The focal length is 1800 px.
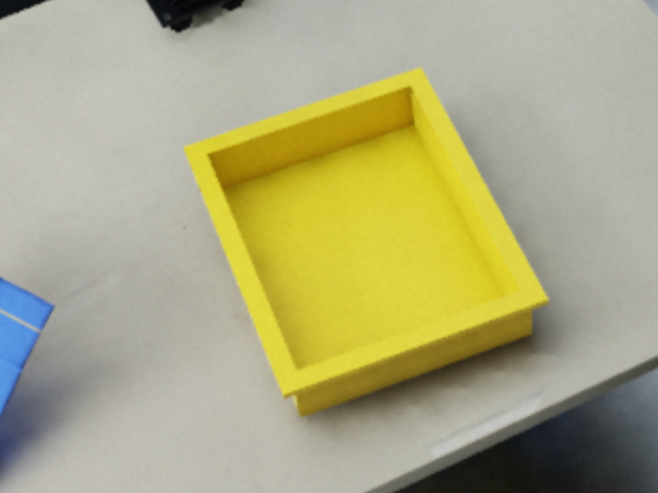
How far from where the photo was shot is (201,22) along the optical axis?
7.459 ft

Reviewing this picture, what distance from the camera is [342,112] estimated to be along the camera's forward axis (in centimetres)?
206.4

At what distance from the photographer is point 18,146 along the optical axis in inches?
85.76

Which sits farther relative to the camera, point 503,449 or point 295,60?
point 503,449

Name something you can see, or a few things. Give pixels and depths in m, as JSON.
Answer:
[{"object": "tub", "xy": [387, 248], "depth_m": 2.015}]

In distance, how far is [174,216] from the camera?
208.4 centimetres

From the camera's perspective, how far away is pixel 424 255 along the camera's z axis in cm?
200.4

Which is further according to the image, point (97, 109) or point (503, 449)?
point (503, 449)

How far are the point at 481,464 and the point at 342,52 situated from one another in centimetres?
77.5

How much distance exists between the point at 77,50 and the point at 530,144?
0.592m

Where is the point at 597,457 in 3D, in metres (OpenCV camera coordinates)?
(0.398, 0.313, 2.688)

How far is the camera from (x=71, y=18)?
7.559 feet

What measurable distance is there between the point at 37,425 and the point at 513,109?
66.4cm

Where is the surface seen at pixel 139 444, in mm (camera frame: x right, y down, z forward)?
(-197, 207, 1900)

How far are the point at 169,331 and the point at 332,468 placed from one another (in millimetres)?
256

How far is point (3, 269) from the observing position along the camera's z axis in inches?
81.25

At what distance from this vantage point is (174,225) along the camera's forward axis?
2.076 m
